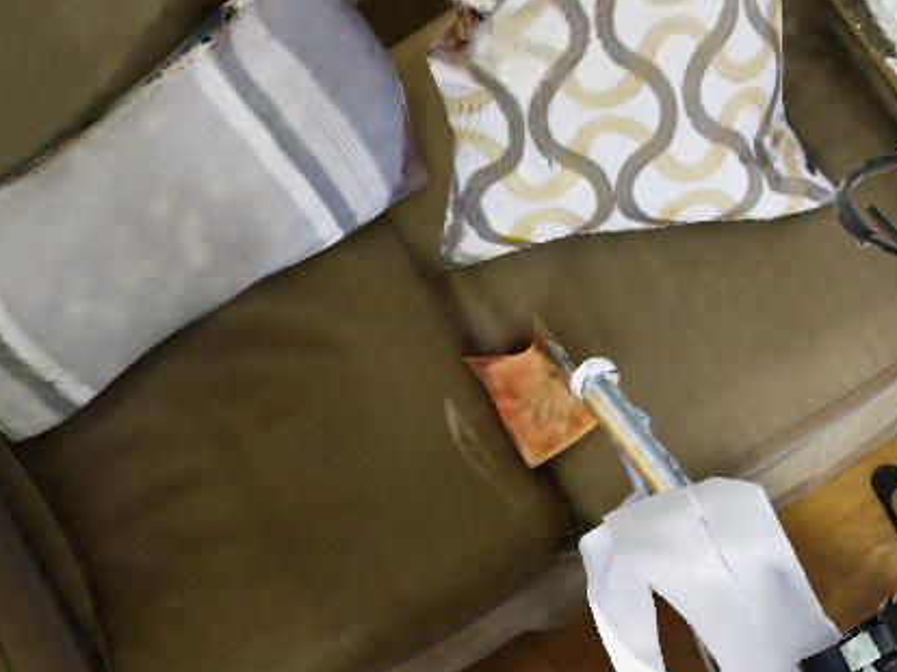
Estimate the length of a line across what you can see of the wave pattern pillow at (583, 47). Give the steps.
Real size ≈ 38.8 cm
Endpoints: (432, 71), (782, 17)
Size in pixels = √((782 − 432)² + (71 − 17)²) = 354 px
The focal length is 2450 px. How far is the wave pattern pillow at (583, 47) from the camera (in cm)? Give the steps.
Depth = focal length × real size / size in pixels = 2450 × 38.8 / 354 = 268.5 cm
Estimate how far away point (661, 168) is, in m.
2.668
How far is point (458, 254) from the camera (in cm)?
273.6
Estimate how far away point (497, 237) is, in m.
2.719
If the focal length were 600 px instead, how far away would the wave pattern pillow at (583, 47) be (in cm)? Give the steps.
Depth = focal length × real size / size in pixels = 600 × 38.8 / 354 = 65.8 cm
